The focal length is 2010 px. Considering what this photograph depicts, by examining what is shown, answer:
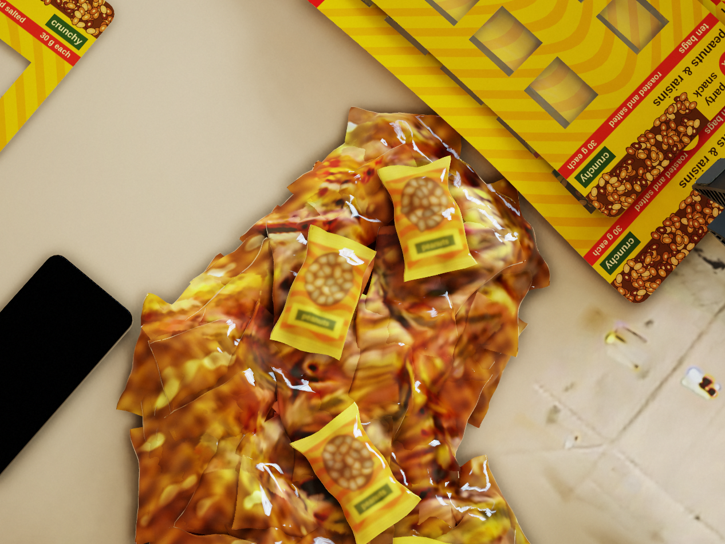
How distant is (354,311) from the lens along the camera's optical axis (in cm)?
139.3

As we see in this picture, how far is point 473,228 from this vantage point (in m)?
1.412

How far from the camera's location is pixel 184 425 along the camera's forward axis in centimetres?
136.9

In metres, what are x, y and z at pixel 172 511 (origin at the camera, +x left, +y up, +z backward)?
(0.129, -0.163, -1.368)

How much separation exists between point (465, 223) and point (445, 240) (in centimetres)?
3.2

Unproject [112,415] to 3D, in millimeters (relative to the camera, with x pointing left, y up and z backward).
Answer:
(175, -101, -1411)

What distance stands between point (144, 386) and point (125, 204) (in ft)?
0.449

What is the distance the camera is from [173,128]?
145.9cm

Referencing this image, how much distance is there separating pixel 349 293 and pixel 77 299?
19.7cm

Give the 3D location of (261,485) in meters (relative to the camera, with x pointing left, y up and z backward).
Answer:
(0.068, -0.144, -1.353)

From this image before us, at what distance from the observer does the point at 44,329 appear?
4.640ft

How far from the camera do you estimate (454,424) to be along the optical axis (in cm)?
139.9

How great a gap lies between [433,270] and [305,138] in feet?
0.487

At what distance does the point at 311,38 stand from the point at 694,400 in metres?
0.382

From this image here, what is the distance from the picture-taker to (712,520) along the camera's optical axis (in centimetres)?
140.6

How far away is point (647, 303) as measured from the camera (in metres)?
1.439

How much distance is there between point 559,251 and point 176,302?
0.277 metres

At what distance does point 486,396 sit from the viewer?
1.417m
